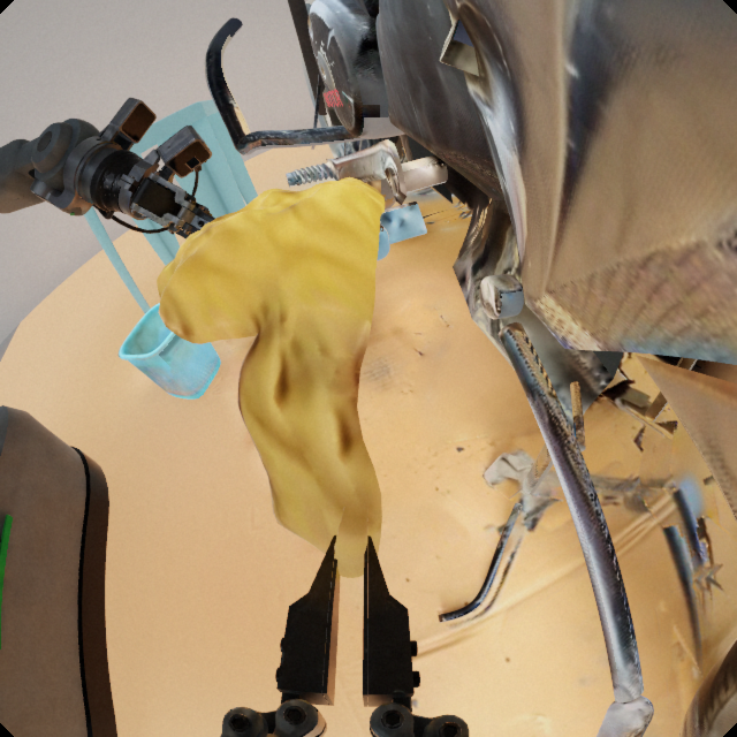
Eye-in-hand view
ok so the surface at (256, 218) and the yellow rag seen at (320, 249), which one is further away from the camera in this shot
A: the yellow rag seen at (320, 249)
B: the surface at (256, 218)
B
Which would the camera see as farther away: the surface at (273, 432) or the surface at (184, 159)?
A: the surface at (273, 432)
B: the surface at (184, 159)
B
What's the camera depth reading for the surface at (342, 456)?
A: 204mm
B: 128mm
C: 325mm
B
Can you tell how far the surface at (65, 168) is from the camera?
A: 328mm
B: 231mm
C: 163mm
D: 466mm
B
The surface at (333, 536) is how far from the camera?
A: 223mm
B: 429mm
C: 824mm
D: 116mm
D
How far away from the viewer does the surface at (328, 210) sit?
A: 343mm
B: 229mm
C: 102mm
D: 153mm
D
